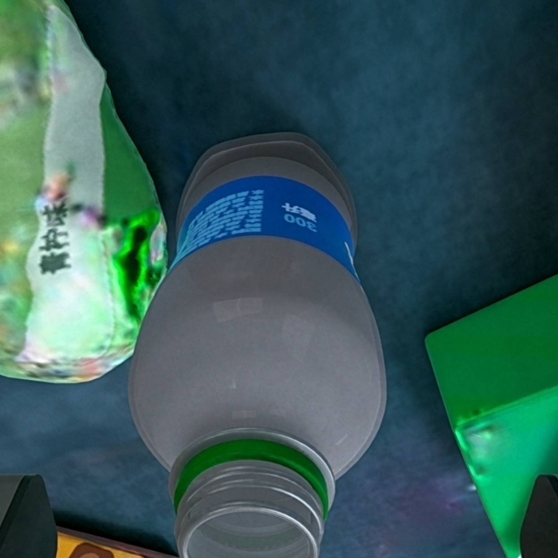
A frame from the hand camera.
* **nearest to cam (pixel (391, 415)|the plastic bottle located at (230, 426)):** the plastic bottle located at (230, 426)
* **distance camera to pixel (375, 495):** 0.330 meters
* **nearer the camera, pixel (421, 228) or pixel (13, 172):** pixel (13, 172)
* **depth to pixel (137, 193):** 0.212 meters
